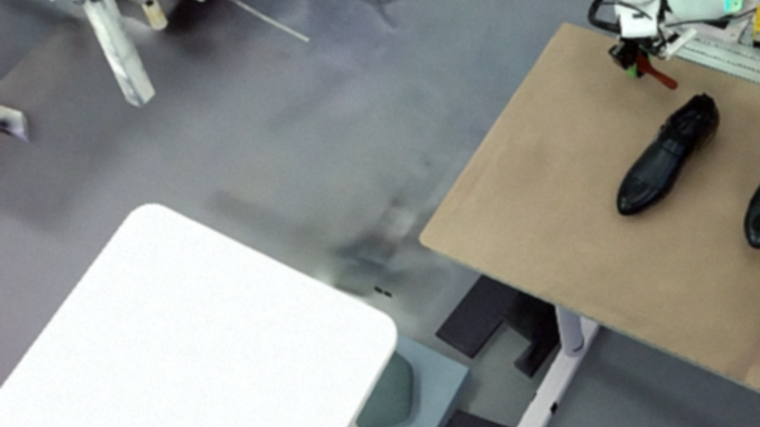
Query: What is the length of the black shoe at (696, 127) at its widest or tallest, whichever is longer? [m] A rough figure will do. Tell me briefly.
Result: The true length of the black shoe at (696, 127), not its pixel size, is 0.3 m.
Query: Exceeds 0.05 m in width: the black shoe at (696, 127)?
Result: Yep.
